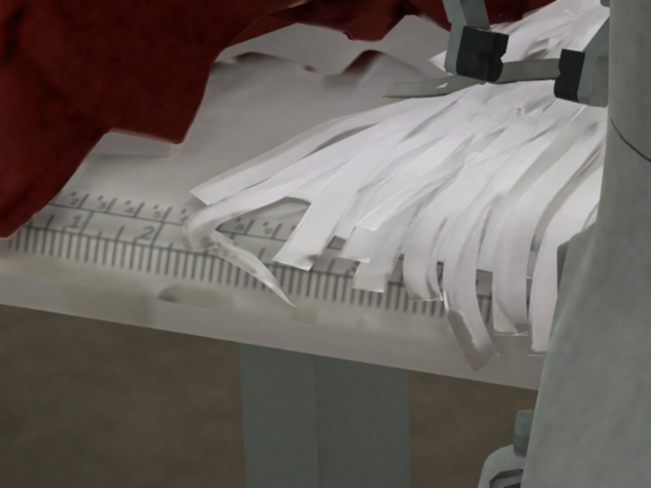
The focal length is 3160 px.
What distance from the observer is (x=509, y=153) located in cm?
110.2

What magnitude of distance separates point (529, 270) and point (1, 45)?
21.4 centimetres

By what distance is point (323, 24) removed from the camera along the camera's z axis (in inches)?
47.37

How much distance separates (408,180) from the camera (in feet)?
3.587

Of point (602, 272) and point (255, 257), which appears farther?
point (255, 257)

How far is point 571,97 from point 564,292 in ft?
0.760

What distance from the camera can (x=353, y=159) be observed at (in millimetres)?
1111

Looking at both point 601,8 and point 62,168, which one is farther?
point 601,8

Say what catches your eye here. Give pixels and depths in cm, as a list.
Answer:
- loose white strip (391, 204): 107.5 cm

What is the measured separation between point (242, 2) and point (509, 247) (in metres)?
0.174

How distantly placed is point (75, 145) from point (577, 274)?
0.991 feet

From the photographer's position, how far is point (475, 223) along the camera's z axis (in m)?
1.073

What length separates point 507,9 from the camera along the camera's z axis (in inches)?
47.72

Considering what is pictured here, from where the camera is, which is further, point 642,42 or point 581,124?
point 581,124

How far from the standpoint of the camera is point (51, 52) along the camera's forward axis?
3.729 ft

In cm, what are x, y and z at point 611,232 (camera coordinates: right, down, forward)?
(7.7, -0.3, 84.6)

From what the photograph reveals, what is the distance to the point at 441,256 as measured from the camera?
1.071 metres

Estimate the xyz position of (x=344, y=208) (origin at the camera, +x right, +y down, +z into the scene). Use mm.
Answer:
(7, -12, 1090)
